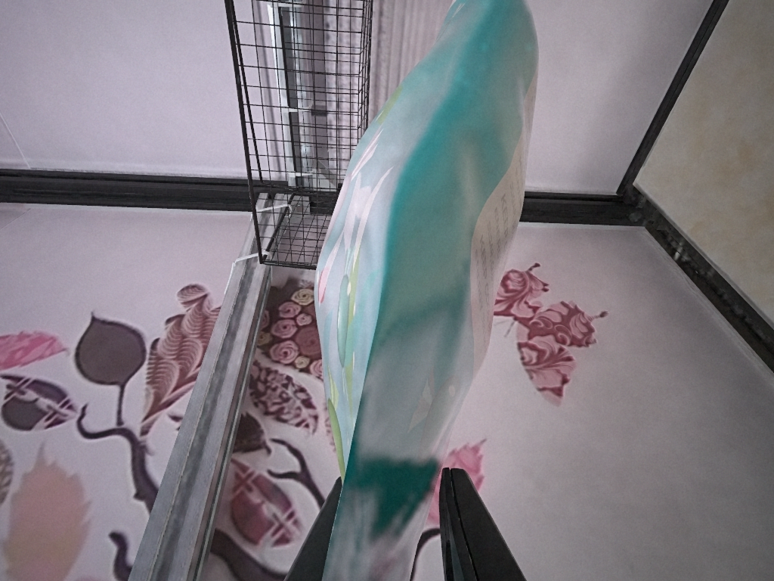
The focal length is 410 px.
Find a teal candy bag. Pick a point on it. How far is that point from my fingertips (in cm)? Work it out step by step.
Where the fingertips would meet: at (402, 499), depth ≈ 9.6 cm
Teal candy bag: at (447, 157), depth ≈ 5.0 cm
Ahead = object depth − fingertip depth = 5.0 − 9.6 = -4.6 cm
Right of the fingertips ≈ 0.4 cm
Down from the fingertips ≈ -6.6 cm
Distance = √(ahead² + right² + down²) = √((-4.6)² + 0.4² + (-6.6)²) = 8.1 cm
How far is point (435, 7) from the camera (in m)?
0.409
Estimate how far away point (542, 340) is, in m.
0.398
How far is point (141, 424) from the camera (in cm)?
30.5
